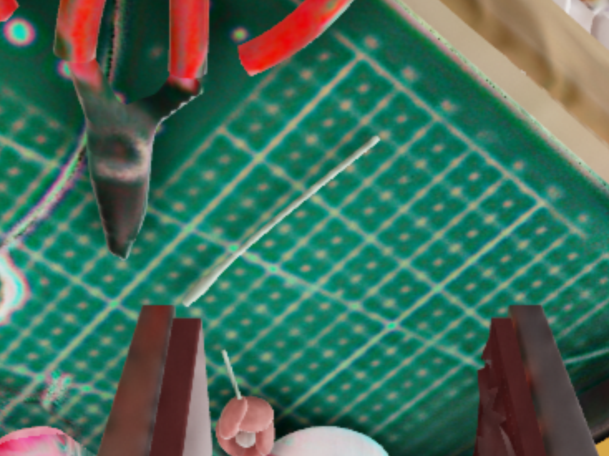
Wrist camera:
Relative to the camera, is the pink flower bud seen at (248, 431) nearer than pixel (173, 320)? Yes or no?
No.
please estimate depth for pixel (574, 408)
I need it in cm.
~9.5 cm.
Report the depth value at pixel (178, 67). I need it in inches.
~6.9 in.
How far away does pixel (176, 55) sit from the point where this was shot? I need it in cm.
~17.5 cm.
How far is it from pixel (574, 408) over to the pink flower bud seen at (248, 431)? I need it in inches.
~5.6 in.
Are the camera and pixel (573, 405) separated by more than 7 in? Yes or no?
No.
